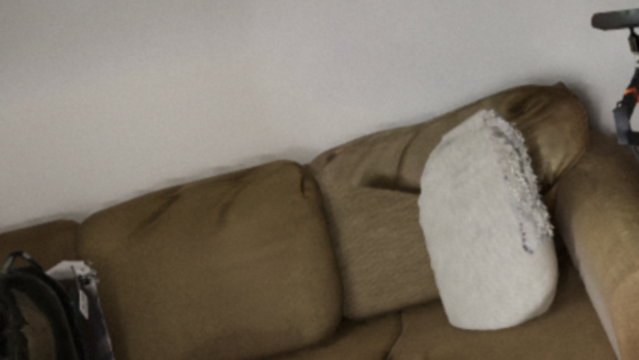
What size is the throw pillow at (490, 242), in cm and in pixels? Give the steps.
Actual size ≈ 45.5 cm
Edges: (459, 124), (513, 326)
Apparent size = √((513 − 459)² + (326 − 124)²) = 209 px
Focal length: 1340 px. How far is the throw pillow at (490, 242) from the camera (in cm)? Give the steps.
Distance = focal length × actual size ÷ apparent size = 1340 × 45.5 ÷ 209 = 291.7 cm
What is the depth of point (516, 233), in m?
2.827
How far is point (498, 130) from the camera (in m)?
2.901
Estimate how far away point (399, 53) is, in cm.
325.8
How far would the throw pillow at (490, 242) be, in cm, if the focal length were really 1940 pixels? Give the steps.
Distance = focal length × actual size ÷ apparent size = 1940 × 45.5 ÷ 209 = 422.3 cm
